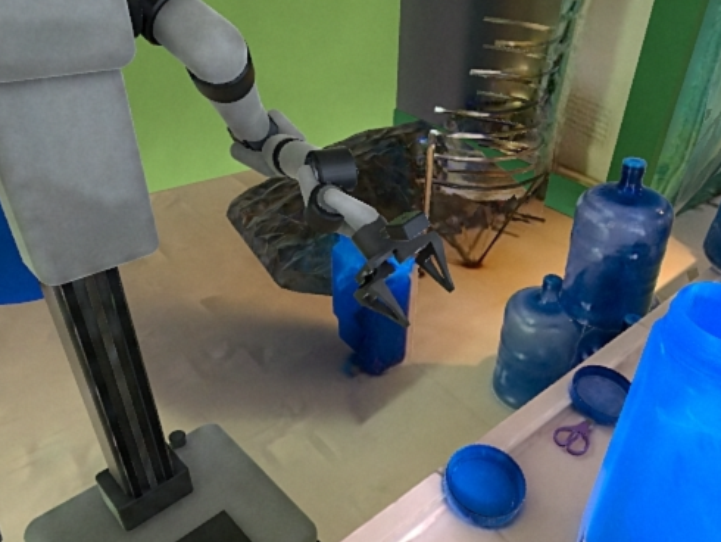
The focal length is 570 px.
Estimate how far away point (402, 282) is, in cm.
181.8
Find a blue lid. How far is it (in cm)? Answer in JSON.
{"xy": [489, 489], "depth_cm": 82.5}
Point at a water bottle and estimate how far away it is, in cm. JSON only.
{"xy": [626, 280], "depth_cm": 152.2}
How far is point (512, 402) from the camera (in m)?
1.87
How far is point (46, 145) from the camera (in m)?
0.70
